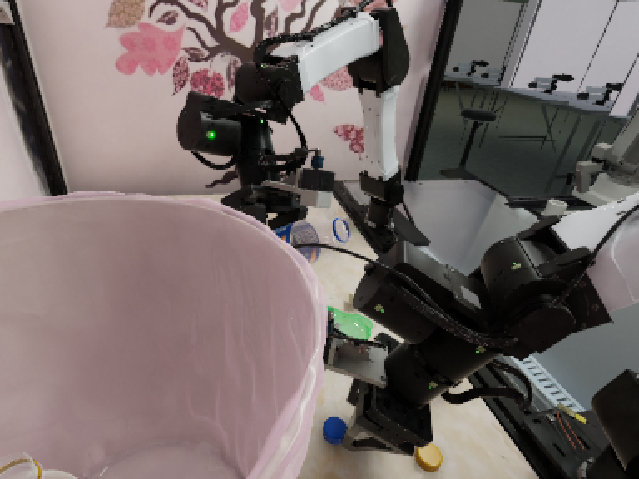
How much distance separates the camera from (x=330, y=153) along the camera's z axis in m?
1.108

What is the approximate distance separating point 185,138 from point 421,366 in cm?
36.8

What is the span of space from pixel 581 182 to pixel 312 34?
920 mm

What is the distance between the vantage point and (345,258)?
770 millimetres

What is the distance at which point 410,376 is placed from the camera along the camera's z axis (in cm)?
33.3

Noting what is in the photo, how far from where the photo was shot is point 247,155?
47.6 centimetres

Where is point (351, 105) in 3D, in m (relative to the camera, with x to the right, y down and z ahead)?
(0.092, -0.390, 1.049)

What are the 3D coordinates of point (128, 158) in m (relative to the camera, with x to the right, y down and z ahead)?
(-0.512, -0.216, 0.945)

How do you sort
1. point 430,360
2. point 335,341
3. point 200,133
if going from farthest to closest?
point 200,133 → point 335,341 → point 430,360

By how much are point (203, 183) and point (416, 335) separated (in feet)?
2.900

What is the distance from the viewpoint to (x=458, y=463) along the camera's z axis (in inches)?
16.67

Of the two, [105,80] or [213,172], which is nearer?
[105,80]

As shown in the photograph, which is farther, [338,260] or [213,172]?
[213,172]

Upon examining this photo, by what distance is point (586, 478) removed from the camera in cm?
39.8

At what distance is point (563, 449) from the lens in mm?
432

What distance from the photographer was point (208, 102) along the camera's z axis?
1.374 ft

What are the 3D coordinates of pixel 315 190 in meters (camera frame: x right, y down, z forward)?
(-0.006, -0.058, 0.422)

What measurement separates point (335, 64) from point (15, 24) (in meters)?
0.701

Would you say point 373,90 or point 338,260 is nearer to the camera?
point 373,90

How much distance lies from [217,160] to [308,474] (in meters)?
0.837

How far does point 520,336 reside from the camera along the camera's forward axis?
0.261 m

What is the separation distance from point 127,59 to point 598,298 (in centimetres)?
98.2

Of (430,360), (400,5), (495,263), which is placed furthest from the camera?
(400,5)
